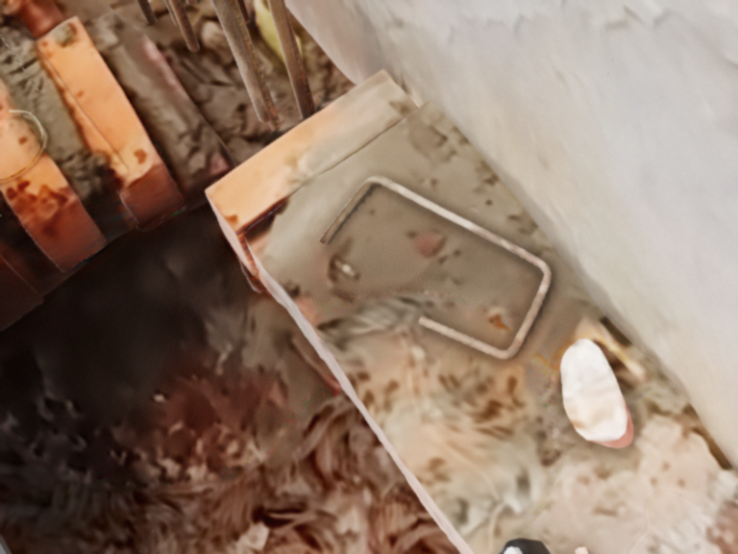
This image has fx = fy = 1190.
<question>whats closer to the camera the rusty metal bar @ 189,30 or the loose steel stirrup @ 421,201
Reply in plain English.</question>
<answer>When the rusty metal bar @ 189,30 and the loose steel stirrup @ 421,201 are compared by distance to the camera, the closer is the loose steel stirrup.</answer>
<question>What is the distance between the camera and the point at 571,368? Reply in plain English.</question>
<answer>Seen from the camera, the point at 571,368 lies at a depth of 75.1 cm.</answer>
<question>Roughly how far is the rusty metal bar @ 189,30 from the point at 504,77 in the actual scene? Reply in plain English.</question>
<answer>Going straight from the rusty metal bar @ 189,30 to the point at 504,77 covers 41.6 cm.</answer>
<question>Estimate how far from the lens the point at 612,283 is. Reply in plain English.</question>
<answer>Seen from the camera, the point at 612,283 lies at a depth of 72.9 cm.</answer>
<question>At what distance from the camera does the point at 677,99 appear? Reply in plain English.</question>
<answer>From the lens, the point at 677,99 is about 49.7 cm away.</answer>
